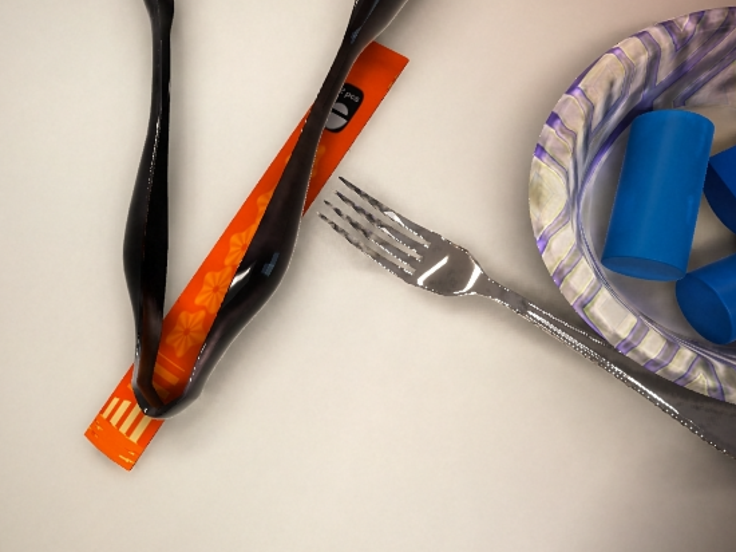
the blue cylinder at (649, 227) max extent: 2.5 inches
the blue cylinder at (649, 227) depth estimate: 8.9 inches
